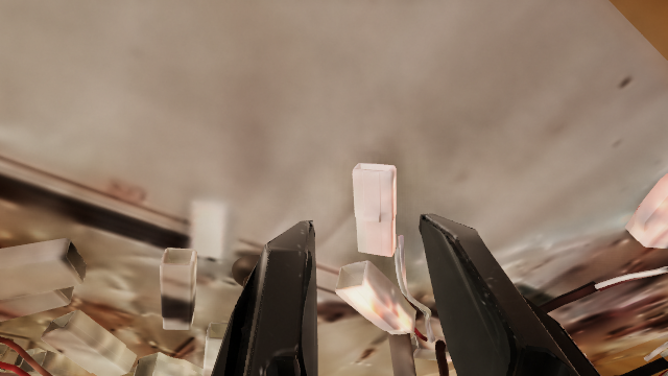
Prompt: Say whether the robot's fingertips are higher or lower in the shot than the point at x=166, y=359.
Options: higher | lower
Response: higher

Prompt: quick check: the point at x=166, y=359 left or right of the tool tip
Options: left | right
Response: left

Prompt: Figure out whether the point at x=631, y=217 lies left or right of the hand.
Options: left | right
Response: right

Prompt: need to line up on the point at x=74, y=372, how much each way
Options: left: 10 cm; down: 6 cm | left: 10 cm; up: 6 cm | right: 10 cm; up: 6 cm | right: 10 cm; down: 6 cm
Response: left: 10 cm; down: 6 cm

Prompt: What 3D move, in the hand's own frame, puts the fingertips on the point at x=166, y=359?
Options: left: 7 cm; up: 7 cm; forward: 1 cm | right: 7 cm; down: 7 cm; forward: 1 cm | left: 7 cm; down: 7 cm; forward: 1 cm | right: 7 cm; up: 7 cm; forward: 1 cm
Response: left: 7 cm; down: 7 cm; forward: 1 cm

